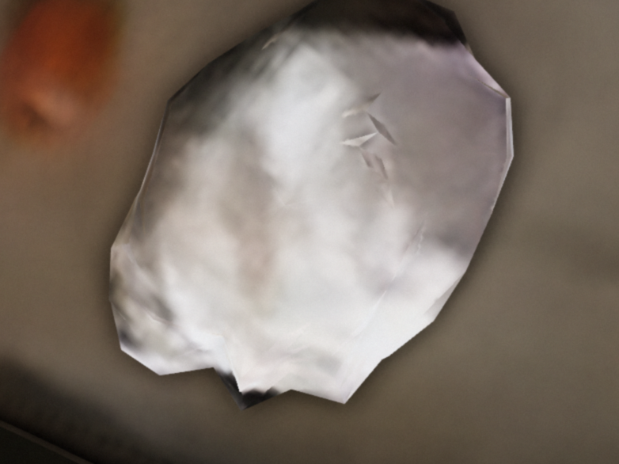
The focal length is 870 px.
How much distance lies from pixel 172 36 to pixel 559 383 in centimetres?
9.7

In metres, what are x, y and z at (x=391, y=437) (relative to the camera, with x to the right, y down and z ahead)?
(0.015, 0.038, 0.162)

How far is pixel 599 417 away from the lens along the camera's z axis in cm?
15.5

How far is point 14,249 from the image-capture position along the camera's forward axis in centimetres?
17.6

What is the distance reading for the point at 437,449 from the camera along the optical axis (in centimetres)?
16.1

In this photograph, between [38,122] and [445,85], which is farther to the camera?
[38,122]

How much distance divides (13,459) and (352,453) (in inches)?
2.62

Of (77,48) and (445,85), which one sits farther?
(77,48)

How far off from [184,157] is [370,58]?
3.7cm

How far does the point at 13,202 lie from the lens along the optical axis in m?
0.176

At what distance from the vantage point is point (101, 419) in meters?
0.173

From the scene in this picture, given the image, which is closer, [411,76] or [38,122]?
[411,76]

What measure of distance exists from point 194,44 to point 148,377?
0.066 meters

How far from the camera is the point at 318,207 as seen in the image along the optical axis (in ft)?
0.481

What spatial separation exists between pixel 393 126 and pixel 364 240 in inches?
0.82

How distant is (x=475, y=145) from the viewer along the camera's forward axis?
0.149m

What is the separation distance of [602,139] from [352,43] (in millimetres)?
47

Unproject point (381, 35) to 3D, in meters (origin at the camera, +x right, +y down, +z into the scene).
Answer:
(0.012, -0.034, 0.151)

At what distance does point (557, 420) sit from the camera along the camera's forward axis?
0.157 m

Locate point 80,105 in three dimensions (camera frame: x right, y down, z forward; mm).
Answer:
(-46, -25, 173)

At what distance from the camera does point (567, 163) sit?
6.12 inches
